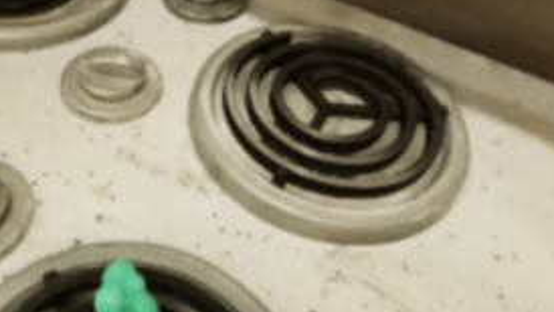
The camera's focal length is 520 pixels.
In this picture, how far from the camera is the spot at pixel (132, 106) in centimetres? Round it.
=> 25
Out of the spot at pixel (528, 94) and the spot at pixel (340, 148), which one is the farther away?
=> spot at pixel (528, 94)
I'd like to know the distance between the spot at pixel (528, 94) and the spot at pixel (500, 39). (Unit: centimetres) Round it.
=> 3
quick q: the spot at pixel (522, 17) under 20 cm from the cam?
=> No.
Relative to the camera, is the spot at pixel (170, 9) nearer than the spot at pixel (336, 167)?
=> No.
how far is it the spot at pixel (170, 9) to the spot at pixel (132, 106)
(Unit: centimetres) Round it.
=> 8
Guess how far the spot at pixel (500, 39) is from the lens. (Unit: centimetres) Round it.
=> 32
